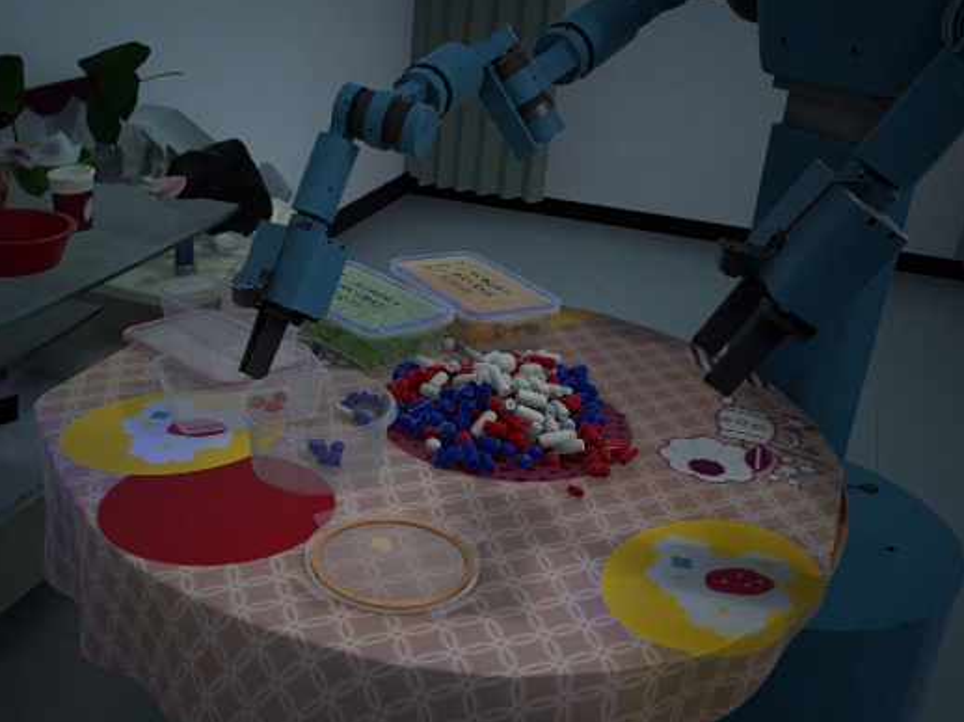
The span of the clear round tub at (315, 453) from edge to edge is 0.13 m.
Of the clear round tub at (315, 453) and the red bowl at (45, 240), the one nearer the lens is the clear round tub.
